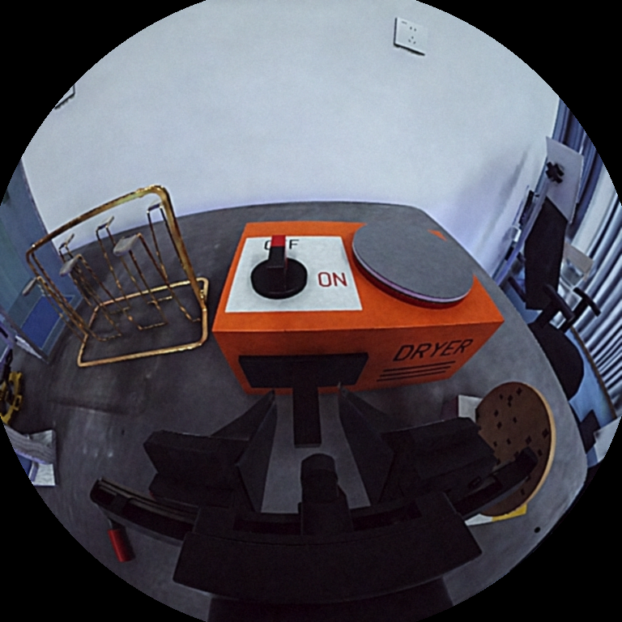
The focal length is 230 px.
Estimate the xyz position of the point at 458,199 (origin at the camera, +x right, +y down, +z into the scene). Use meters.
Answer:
(0.481, -0.362, 0.564)

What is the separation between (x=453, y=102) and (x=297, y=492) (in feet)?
2.698

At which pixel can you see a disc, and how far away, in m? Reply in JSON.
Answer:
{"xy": [383, 251], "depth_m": 0.169}

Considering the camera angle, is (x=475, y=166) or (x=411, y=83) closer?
(x=411, y=83)

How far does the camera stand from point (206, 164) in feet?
1.344

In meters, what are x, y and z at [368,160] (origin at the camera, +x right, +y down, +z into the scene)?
(0.145, -0.376, 0.466)

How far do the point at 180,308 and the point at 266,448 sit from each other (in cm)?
25.4

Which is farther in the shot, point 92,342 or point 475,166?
point 475,166

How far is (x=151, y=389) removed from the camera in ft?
0.647

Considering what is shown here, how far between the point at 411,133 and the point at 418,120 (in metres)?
0.045

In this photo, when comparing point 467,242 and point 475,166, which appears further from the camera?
point 467,242

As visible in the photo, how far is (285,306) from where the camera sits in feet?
0.467

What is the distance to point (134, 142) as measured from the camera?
0.307 m

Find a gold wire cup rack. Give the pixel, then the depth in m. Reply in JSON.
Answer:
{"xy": [124, 242], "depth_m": 0.139}

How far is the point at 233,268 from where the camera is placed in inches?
6.59

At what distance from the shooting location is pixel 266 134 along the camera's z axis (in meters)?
0.389

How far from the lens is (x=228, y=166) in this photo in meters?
0.429

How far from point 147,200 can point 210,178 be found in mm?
185

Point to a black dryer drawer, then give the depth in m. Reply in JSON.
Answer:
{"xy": [261, 376], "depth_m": 0.164}

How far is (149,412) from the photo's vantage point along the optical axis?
18.0 cm
